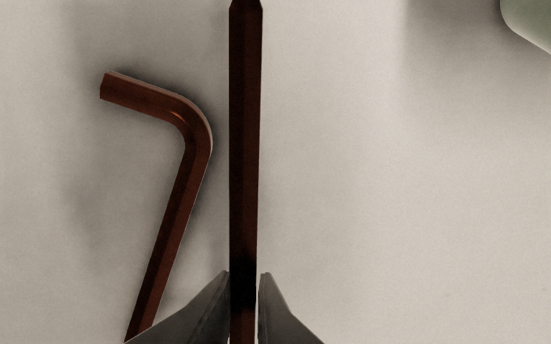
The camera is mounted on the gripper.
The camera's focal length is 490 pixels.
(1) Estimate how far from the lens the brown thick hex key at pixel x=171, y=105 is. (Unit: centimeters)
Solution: approx. 18.3 cm
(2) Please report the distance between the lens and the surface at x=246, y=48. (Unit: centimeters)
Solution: approx. 11.2 cm
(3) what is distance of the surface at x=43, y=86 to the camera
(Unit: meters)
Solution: approx. 0.190 m
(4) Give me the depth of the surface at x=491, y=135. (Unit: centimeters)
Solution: approx. 20.0 cm
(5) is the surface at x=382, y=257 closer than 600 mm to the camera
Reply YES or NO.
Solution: YES
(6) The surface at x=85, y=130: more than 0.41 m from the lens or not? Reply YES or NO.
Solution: NO
